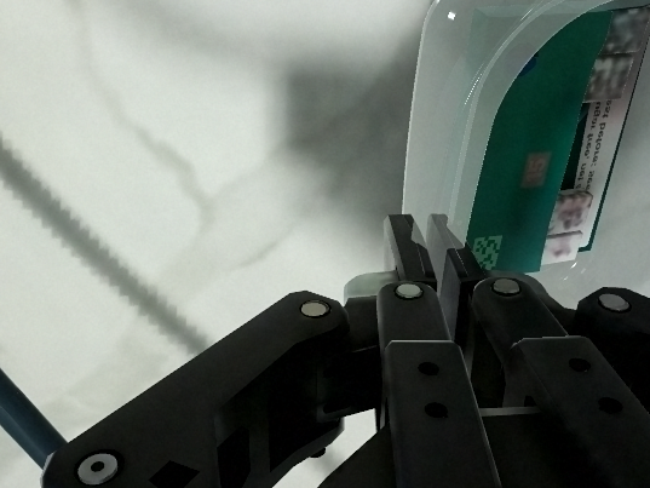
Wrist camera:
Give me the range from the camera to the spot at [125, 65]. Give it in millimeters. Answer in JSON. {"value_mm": 185}
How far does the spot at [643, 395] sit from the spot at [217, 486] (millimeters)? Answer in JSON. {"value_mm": 86}
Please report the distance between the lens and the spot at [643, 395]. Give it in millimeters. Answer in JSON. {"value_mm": 127}
